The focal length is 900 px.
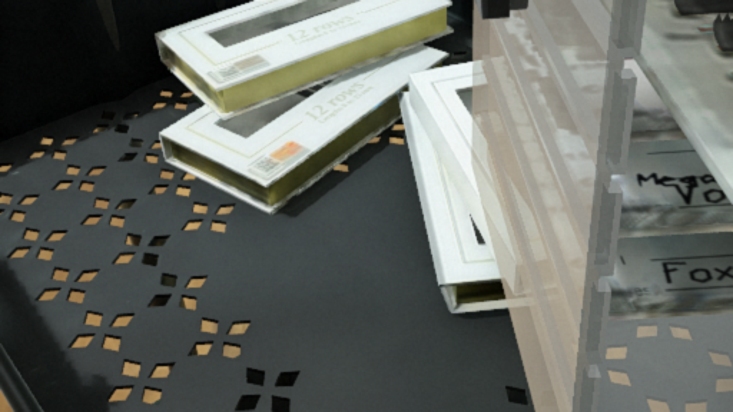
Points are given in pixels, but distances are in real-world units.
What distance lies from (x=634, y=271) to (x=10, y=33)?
30.3cm

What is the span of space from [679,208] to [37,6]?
12.21 inches

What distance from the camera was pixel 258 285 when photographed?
0.31 m

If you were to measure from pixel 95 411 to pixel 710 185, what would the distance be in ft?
0.65

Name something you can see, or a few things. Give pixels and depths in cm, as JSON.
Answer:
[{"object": "white box", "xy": [461, 269], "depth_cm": 28.9}]

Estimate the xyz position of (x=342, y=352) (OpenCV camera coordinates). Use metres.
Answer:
(-0.007, 0.046, 0.283)

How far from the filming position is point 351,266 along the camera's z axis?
0.31 meters

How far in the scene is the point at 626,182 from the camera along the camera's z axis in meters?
0.14

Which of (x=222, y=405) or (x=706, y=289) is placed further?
(x=222, y=405)

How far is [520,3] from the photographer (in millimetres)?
149

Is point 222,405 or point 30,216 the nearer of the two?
point 222,405

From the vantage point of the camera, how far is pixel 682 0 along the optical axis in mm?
114

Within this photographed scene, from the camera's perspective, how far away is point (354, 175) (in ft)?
1.16

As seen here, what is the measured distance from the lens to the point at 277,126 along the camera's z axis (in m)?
0.36

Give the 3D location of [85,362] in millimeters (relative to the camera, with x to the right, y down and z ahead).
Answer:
(-89, 49, 285)

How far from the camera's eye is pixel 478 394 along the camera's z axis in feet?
0.88

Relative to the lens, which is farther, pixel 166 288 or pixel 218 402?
pixel 166 288
